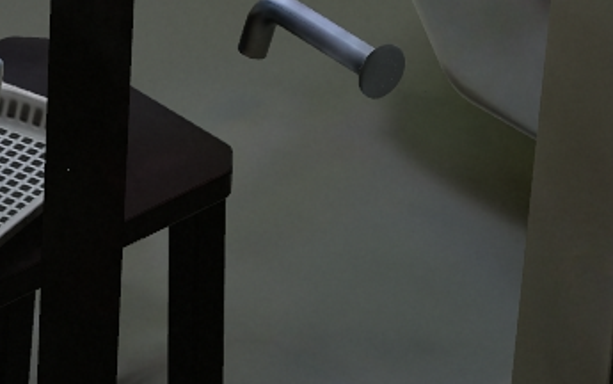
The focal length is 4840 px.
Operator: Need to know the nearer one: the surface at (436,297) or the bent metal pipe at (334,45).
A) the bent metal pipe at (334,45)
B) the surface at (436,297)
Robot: A) the bent metal pipe at (334,45)
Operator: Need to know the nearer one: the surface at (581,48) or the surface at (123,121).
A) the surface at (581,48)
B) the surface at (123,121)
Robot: B) the surface at (123,121)
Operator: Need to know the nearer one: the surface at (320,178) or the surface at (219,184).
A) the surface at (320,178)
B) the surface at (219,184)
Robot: B) the surface at (219,184)
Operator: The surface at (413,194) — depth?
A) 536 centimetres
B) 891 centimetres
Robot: A) 536 centimetres
